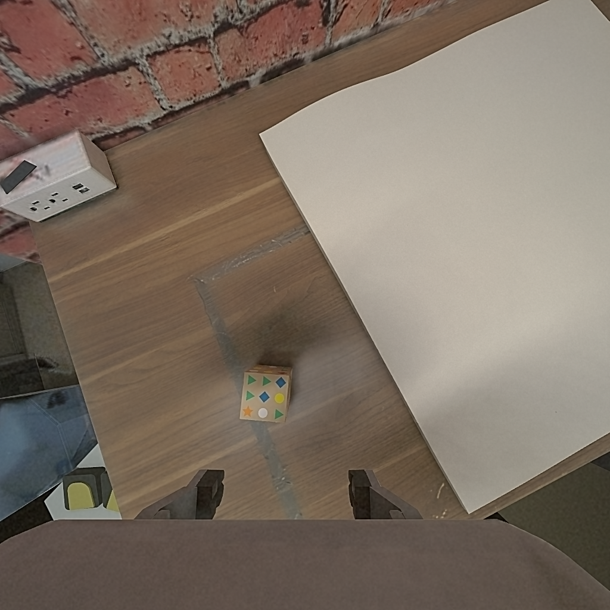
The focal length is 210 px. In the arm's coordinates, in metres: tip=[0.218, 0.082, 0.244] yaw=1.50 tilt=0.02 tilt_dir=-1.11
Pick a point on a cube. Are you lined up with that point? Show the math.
Cube: at (273, 392)
Going straight down, the gripper lands at: (298, 397)
Error right in the image ~ -0.029 m
Error up in the image ~ 0.022 m
Image right, in the arm's axes = (cos(yaw), sin(yaw)) = (cos(1.50), sin(1.50)) = (0.071, 0.997)
Image up, in the arm's axes = (-sin(yaw), cos(yaw)) = (-0.997, 0.071)
Move = error right * image right + error up * image up = -0.029 * (0.071, 0.997) + 0.022 * (-0.997, 0.071) = (-0.024, -0.027) m
Target = tip + move = (0.218, 0.082) + (-0.024, -0.027) = (0.194, 0.055) m
Distance to move = sqrt((-0.024)**2 + (-0.027)**2) = 0.036 m
Lined up (within 0.02 m)? 0.036 >= 0.02, so no
